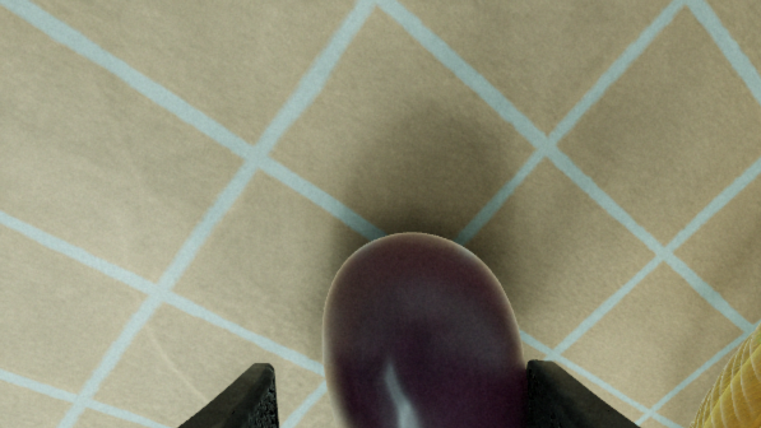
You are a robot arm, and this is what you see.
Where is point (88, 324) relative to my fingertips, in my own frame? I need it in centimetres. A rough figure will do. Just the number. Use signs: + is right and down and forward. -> [-7, -2, 1]
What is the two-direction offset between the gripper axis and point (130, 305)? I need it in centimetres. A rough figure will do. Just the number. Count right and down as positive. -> [-6, -2]
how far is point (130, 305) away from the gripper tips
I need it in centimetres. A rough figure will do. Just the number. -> 6
